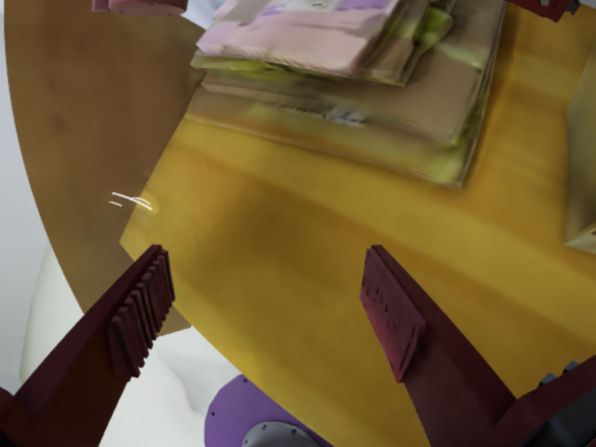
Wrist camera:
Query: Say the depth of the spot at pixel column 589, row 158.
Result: roughly 14.3 centimeters
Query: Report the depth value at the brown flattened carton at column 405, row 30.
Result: roughly 22.8 centimeters
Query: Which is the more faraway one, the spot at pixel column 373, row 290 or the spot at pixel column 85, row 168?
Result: the spot at pixel column 85, row 168
